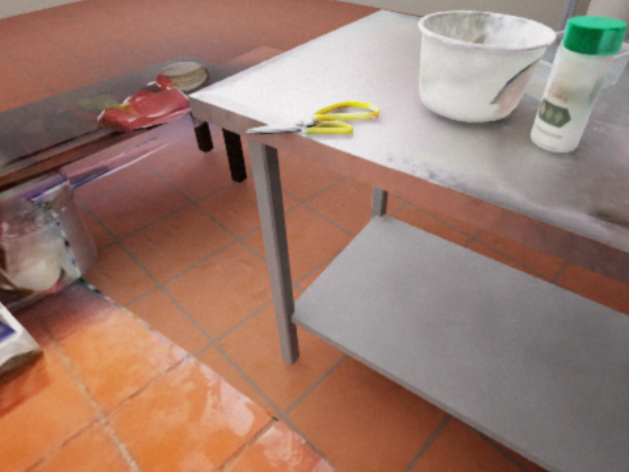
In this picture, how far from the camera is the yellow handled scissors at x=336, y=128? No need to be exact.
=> 56 centimeters.
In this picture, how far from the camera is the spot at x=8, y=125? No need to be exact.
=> 132 centimeters.
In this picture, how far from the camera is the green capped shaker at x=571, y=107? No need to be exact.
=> 48 centimeters.
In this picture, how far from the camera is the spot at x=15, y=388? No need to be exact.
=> 117 centimeters.
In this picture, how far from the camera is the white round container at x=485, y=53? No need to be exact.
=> 50 centimeters.
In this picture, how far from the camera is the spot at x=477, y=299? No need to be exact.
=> 105 centimeters.
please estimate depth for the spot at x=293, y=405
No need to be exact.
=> 108 centimeters.
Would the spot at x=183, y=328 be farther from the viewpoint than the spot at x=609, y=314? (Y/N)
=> Y.
